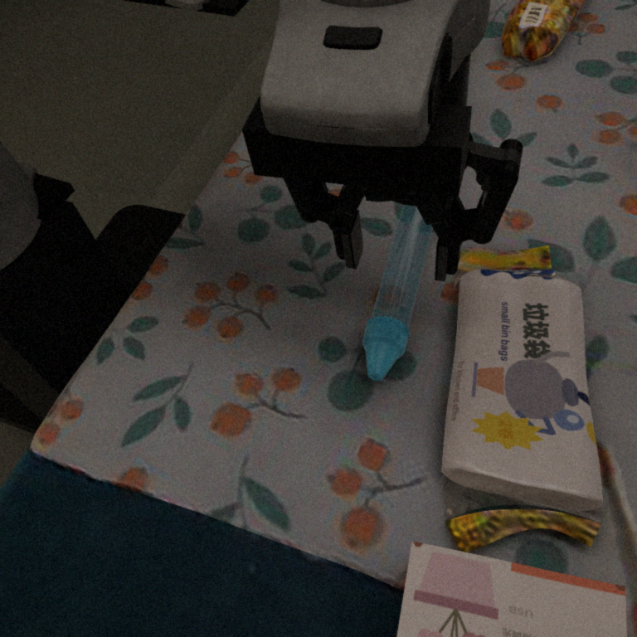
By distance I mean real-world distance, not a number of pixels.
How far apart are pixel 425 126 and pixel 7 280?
0.477m

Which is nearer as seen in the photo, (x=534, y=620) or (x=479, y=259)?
(x=534, y=620)

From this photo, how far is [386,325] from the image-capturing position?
1.459 feet

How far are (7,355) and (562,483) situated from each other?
54.6 cm

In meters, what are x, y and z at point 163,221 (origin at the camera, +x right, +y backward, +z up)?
(-0.349, -1.393, 0.220)

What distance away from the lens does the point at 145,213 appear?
1.415 m

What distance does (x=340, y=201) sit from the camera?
36.3 centimetres

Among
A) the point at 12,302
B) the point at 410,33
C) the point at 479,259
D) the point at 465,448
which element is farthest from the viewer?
the point at 12,302

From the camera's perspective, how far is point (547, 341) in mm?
426

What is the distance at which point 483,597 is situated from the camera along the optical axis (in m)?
0.289

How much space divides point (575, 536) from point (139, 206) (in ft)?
4.157

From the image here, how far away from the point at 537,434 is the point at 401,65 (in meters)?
0.257

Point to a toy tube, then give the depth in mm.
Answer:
(376, 340), 442 mm

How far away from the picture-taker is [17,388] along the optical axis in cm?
76.4

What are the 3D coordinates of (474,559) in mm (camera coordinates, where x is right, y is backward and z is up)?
(75, -299, -117)

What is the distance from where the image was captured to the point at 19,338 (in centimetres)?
60.5

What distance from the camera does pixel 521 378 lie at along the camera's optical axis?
41.3 cm

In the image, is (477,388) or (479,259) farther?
(479,259)
